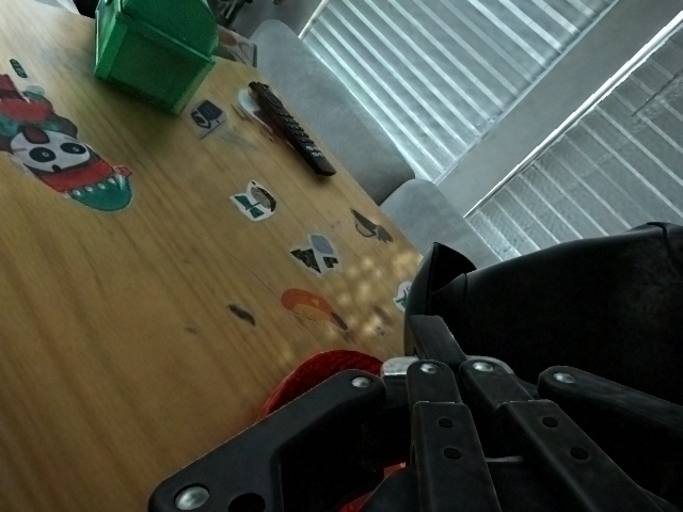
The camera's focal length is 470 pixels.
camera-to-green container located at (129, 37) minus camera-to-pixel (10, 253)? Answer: 142 millimetres
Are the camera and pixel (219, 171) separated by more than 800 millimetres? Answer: no
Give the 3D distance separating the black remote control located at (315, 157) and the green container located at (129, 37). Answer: 234 millimetres
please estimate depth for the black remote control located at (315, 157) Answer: 557 millimetres
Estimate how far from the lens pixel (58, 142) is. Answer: 314 millimetres
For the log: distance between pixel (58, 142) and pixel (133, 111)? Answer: 98 millimetres
